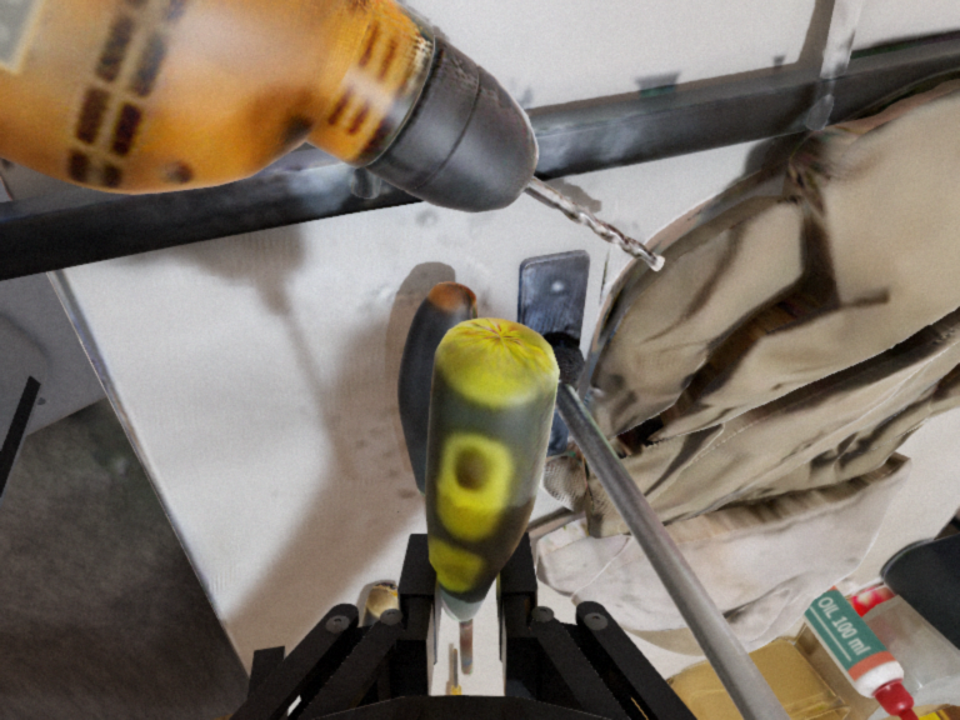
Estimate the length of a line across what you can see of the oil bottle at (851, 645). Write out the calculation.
Real span ≈ 3.8 cm
Endpoints: (833, 660), (871, 630)
Span in pixels = sqrt((871 - 833)^2 + (660 - 630)^2) = 48 px
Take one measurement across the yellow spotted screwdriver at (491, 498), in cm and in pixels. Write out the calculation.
Real span ≈ 2.0 cm
Endpoints: (425, 490), (534, 504)
Span in pixels = sqrt((534 - 425)^2 + (504 - 490)^2) = 110 px
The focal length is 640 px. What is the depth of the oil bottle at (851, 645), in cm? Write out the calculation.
Distance = focal length * real span / span in pixels = 640 * 3.8 / 48 = 50.7 cm
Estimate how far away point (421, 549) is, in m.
0.143
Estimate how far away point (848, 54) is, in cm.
23.9
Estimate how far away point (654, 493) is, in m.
0.342
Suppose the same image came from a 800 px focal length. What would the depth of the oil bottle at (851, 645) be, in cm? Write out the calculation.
Distance = focal length * real span / span in pixels = 800 * 3.8 / 48 = 63.3 cm
